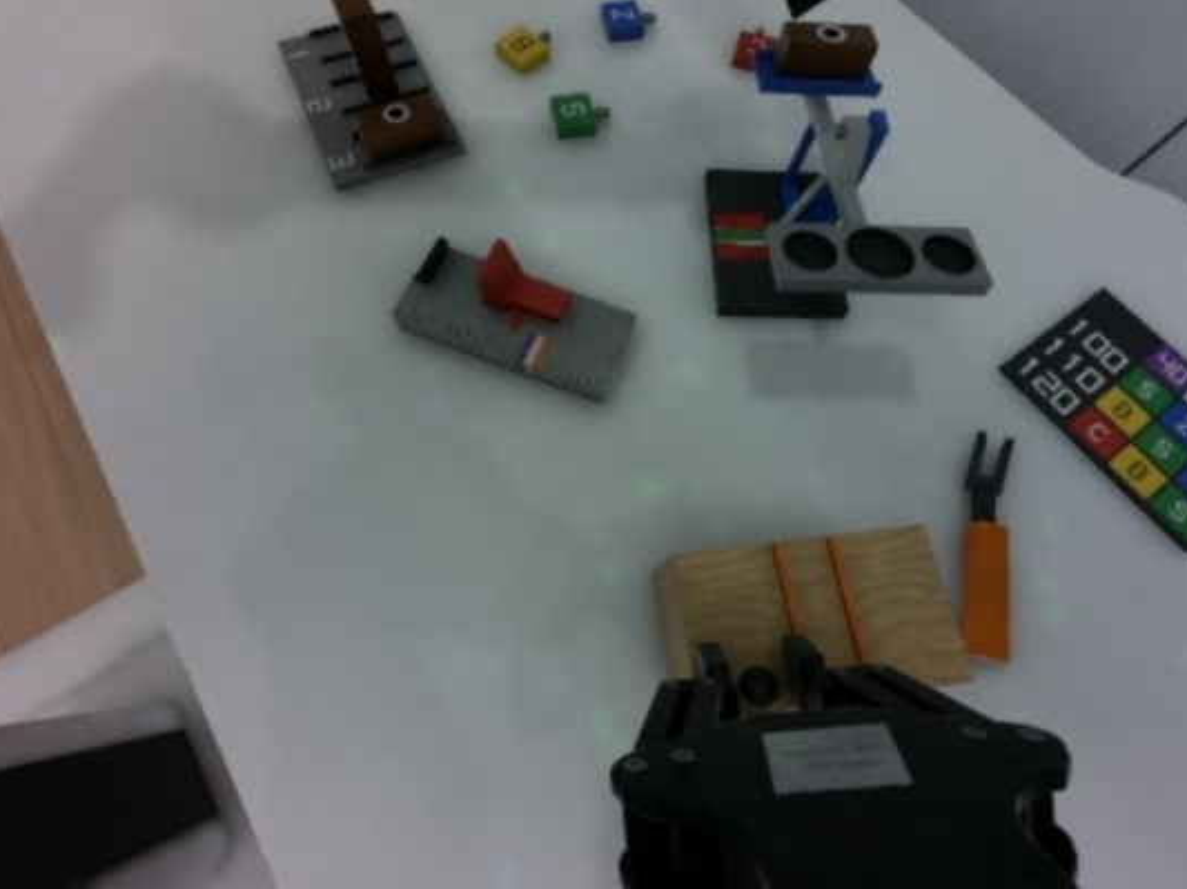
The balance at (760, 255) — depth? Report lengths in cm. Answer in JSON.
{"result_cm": 30.7}
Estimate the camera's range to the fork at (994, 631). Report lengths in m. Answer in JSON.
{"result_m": 0.239}
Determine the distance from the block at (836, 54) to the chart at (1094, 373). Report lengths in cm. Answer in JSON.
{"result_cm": 21.5}
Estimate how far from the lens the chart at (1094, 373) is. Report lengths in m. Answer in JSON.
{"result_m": 0.296}
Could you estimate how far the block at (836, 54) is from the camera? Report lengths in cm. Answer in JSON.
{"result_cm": 27.1}
